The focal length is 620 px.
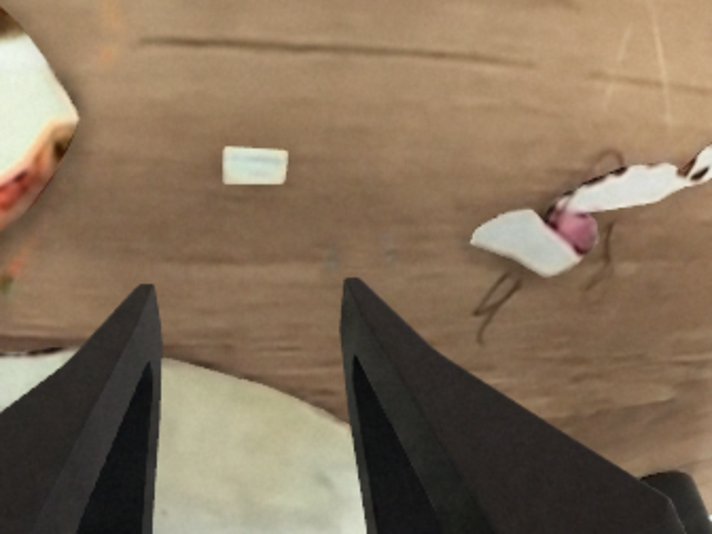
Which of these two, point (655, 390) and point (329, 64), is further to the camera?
point (655, 390)

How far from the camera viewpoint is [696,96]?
0.529 feet

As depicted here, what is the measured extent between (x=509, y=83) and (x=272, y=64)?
0.197 ft

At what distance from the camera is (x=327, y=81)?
141mm

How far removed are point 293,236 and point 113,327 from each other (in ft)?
0.27

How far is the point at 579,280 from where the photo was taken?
20.2 cm

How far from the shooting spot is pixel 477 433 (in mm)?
67

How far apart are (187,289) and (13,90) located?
76mm

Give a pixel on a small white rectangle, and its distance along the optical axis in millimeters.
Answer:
(261, 162), 149 millimeters

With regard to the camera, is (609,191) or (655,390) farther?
(655,390)

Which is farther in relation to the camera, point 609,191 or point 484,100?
point 609,191

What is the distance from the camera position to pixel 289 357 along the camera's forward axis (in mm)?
201

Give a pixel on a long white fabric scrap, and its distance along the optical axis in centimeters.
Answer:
(573,232), 17.7 centimeters

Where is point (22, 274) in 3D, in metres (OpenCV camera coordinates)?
(-0.097, 0.004, 0.163)

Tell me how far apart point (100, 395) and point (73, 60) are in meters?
0.09

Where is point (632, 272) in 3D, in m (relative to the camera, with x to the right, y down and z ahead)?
(0.098, 0.004, 0.204)

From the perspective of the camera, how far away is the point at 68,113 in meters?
0.13

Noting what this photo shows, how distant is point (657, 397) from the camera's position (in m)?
0.27

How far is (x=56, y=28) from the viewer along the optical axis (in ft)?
0.39
